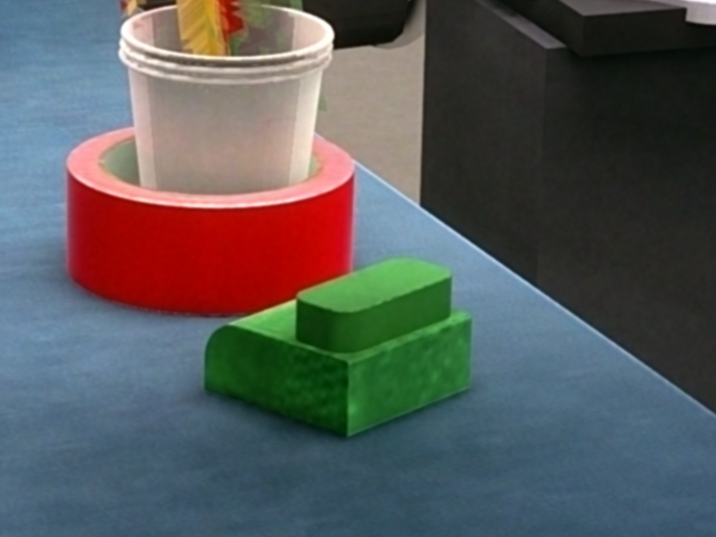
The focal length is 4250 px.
**Question:** distance camera the green toy block near (399, 319)
Answer in meters.
**Answer:** Its depth is about 1.37 meters.

**Question:** what depth is the cup near (277, 69) at
Answer in meters.
**Answer:** Somewhere near 1.46 meters.

**Question:** the depth at the spot at pixel (683, 138), in meters?
**Answer:** Its depth is about 1.84 meters.

**Question:** Depth reading at the spot at pixel (293, 75), in meters?
**Answer:** Maybe 1.46 meters.

**Question:** Please determine how far apart the spot at pixel (497, 185) and the green toy block near (399, 319) are. Answer in meters.
**Answer:** Roughly 0.50 meters.

